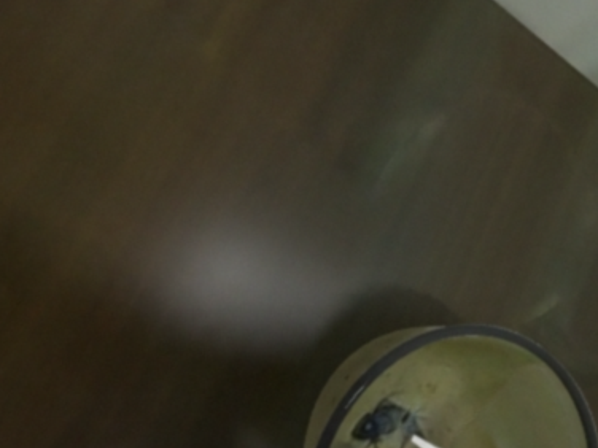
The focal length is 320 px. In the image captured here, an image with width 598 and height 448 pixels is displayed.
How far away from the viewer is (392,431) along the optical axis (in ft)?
0.452

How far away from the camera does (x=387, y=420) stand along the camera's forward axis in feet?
0.452

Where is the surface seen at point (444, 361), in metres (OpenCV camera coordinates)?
(0.068, 0.066, 0.136)

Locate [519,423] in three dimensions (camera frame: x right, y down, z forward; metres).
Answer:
(0.099, 0.092, 0.127)

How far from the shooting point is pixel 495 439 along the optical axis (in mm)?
132

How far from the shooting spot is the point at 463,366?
5.34 inches

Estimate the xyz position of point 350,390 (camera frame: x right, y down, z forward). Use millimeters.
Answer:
(16, 53, 91)

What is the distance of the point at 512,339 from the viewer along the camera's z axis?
0.334ft

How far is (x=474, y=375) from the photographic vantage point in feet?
0.444

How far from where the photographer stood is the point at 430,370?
13.8 centimetres

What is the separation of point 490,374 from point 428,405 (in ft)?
0.106

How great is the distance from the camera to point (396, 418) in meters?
0.139

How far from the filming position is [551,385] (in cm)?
11.1
